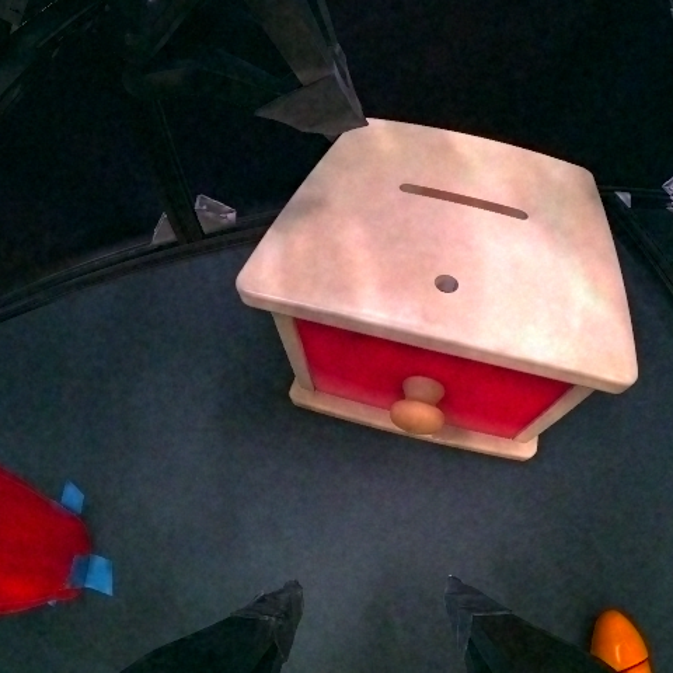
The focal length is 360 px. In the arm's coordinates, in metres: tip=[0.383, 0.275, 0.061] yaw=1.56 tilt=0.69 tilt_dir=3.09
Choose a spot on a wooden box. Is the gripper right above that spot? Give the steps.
Wooden box: at (435, 306)
Spot straight below the gripper: (371, 572)
Gap right in the picture ≈ 0.019 m
Gap up in the picture ≈ 0.090 m
Picture right, in the arm's axes = (cos(yaw), sin(yaw)) = (cos(1.56), sin(1.56)) = (0.011, 1.000)
Picture up, in the arm's axes = (-sin(yaw), cos(yaw)) = (-1.000, 0.011)
Move = gap right · picture right + gap up · picture up = 0.019 · (0.011, 1.000) + 0.090 · (-1.000, 0.011) = (-0.090, 0.020) m
New position = tip + move = (0.383, 0.275) + (-0.090, 0.020) = (0.293, 0.295) m
Length of the move = √((-0.090)² + 0.020²) = 0.092 m
Lined up (within 0.02 m)? 0.092 ≥ 0.02, so no
